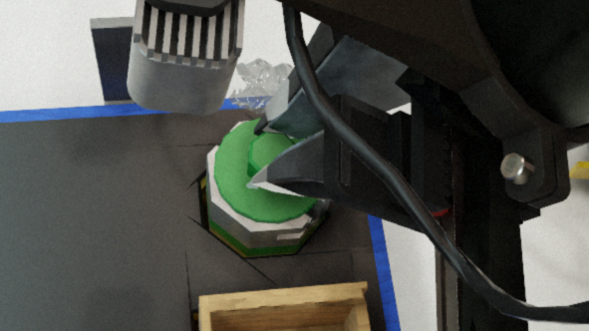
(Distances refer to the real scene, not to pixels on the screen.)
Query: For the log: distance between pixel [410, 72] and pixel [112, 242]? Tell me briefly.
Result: About 5.8 inches.
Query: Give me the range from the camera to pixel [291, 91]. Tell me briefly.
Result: 10.9 inches from the camera.
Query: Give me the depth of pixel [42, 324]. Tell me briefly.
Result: Depth: 11.6 inches.
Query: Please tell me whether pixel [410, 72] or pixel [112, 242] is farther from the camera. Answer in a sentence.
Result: I'd go with pixel [112, 242].
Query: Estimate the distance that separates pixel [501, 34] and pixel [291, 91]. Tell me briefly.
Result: Approximately 3.7 inches.
